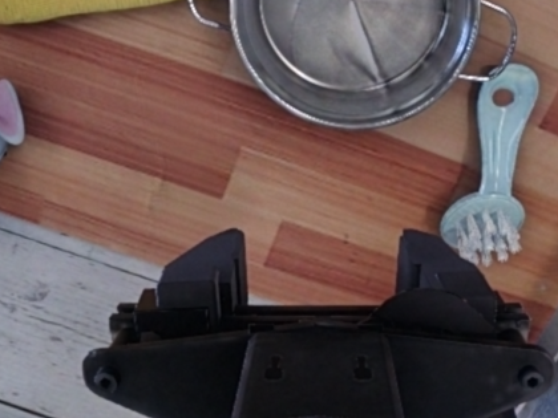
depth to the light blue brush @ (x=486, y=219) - 30 centimeters
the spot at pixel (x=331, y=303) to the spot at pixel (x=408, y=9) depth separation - 7 centimeters
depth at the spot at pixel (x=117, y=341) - 15 centimeters
